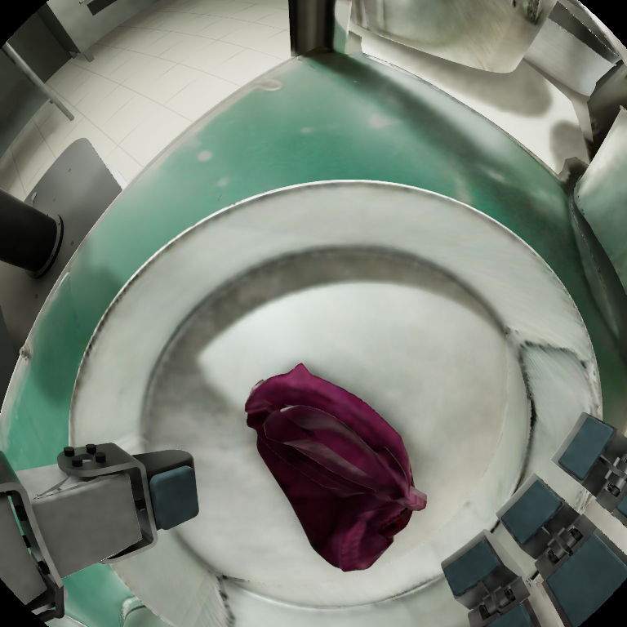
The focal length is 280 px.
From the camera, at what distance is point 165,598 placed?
0.249 ft

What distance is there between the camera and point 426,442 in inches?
5.09

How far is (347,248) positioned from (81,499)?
14.9 cm

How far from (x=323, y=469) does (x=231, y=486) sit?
0.190 ft

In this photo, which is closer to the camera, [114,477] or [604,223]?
[114,477]

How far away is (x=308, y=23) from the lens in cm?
14.3

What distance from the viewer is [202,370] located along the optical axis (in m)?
0.134

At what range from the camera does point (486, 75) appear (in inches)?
6.57

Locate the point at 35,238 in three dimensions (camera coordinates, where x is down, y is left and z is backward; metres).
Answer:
(-0.180, 0.671, -0.429)

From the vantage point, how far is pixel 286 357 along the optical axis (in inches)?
5.31

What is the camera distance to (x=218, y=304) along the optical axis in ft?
0.453

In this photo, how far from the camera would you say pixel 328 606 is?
11.4 cm

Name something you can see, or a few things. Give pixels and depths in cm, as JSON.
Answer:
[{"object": "purple cloth", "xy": [353, 452], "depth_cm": 9.4}]

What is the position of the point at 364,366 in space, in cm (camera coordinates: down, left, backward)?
(2.6, -2.5, -13.4)

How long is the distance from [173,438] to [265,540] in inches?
3.06

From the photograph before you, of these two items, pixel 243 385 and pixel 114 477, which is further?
pixel 243 385

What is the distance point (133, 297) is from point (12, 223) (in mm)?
684

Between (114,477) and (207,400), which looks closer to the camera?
(114,477)
